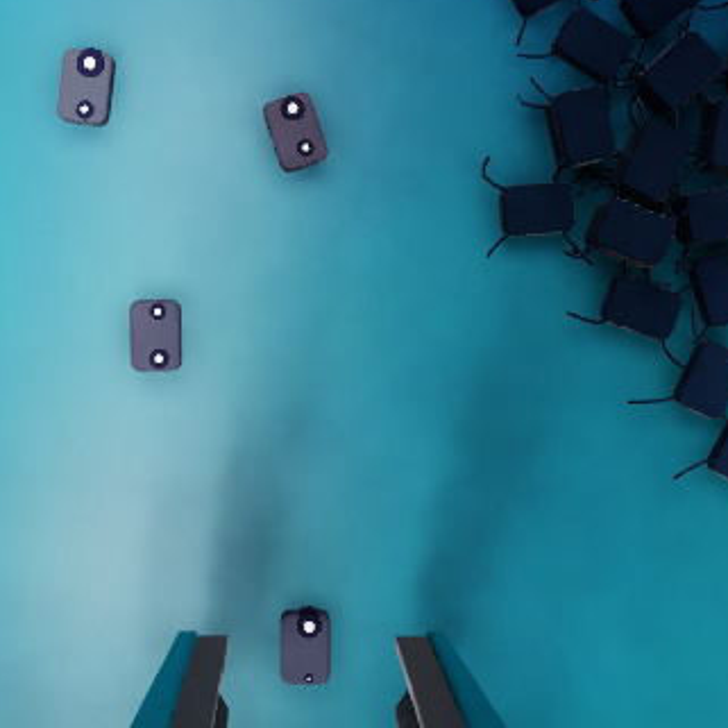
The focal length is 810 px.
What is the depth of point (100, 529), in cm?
21.3
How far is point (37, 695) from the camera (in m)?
0.213
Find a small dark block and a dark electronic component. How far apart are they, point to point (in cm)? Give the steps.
Small dark block: pixel (302, 670), depth ≈ 20.9 cm
Dark electronic component: pixel (722, 375), depth ≈ 20.9 cm
Gap across the image ≈ 13.3 cm
Depth gap = 20.9 − 20.9 = 0.0 cm
Straight-line distance = √(gap across the image² + depth gap²) = √(13.3² + 0.0²) = 13.3 cm
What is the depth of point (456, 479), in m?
0.213
